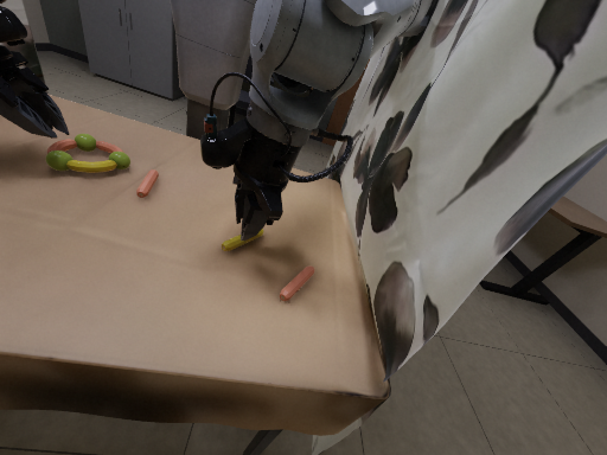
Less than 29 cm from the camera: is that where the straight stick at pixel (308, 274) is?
no
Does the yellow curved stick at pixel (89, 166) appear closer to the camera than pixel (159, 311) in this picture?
no
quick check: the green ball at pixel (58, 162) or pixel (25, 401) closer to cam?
pixel (25, 401)
